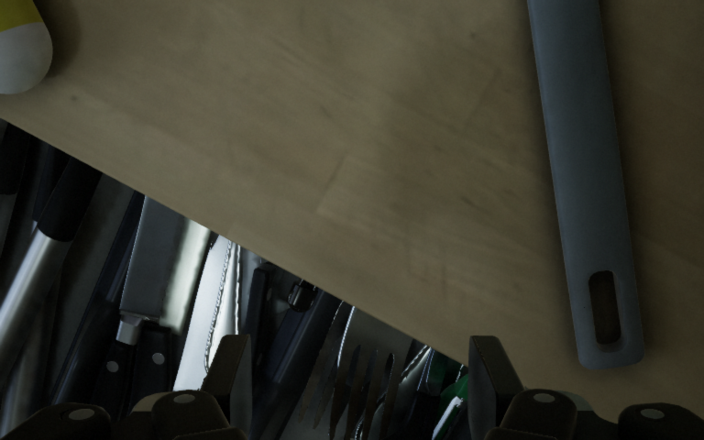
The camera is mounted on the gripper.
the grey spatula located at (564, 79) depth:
0.25 m
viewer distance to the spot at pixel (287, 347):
0.48 m
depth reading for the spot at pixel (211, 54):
0.27 m
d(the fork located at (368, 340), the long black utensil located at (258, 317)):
0.06 m
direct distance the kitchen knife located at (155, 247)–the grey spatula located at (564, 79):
0.28 m
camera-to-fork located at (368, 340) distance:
0.47 m
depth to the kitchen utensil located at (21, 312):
0.45 m
